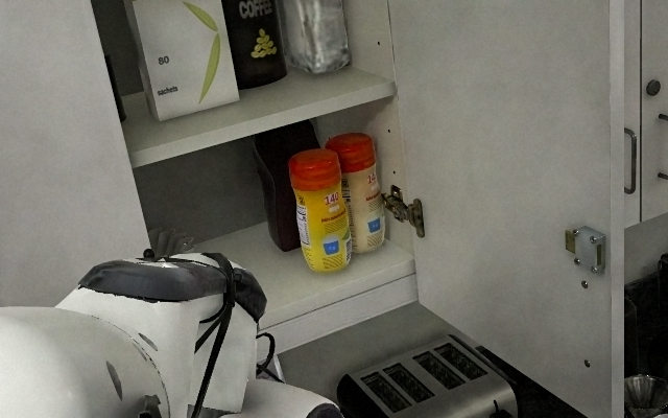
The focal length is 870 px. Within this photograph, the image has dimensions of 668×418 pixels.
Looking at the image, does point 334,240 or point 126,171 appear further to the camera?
point 334,240

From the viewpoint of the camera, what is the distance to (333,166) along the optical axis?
1227 millimetres

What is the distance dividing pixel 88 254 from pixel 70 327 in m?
0.72

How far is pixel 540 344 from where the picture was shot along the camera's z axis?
3.472 feet

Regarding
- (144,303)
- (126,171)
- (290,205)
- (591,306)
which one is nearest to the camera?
(144,303)

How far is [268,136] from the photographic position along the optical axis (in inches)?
53.09

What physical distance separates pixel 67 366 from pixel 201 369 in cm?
30.8

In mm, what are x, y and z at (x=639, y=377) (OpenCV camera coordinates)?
(589, 325, 1675)

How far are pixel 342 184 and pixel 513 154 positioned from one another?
351mm

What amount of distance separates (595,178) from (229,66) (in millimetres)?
532

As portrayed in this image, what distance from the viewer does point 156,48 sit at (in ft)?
3.71

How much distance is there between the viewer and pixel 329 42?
125.9 centimetres

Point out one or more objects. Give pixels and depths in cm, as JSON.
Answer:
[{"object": "yellow creamer bottle", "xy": [323, 228], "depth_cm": 124.8}, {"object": "cabinet door", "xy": [500, 201], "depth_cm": 104.4}, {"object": "white carton", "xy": [186, 54], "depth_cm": 115.1}]

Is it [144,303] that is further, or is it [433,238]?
[433,238]

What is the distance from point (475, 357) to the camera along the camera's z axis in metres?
1.63

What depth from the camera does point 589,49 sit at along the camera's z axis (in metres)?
0.84

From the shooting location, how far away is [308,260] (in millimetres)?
1287

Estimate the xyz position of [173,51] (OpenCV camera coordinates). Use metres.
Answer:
(-0.211, -0.207, 1.142)
